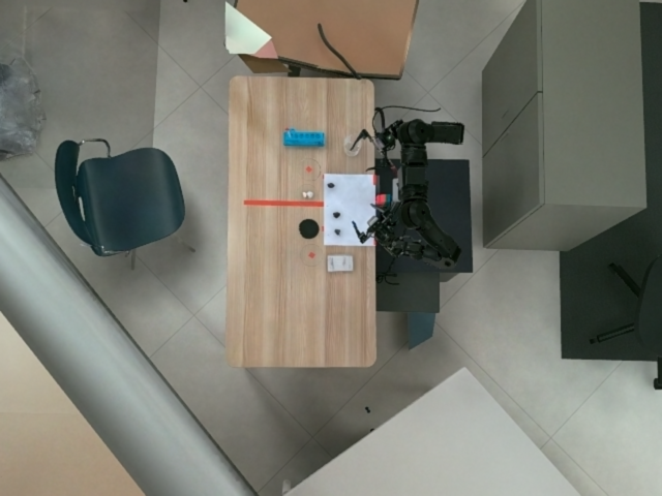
Am I right that the white streak plate seen at (345, 265) is closer to the camera than the point at (214, 31), or not? (Y/N)

Y.

Am I right that the blue test tube rack seen at (300, 137) is closer to the camera than the point at (486, 153), or not? (Y/N)

Y.

Am I right that the point at (634, 247) is closer to the camera than the empty clear petri dish seen at (309, 252), or not? (Y/N)

N.

